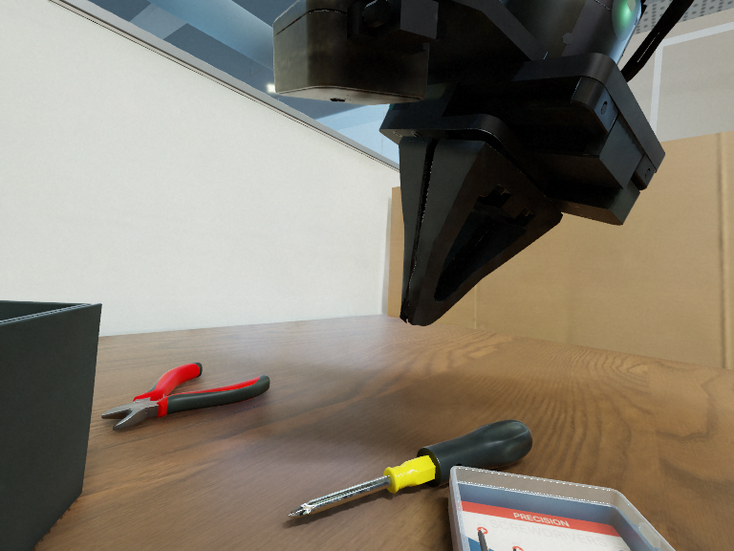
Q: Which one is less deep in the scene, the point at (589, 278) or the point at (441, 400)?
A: the point at (441, 400)
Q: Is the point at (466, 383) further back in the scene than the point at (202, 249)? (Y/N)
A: N
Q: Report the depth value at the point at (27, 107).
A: approx. 37.6 cm
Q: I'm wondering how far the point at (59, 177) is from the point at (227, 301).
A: approx. 25.9 cm
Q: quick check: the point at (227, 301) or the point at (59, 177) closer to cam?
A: the point at (59, 177)
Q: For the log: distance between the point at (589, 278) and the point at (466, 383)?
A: approx. 43.4 cm
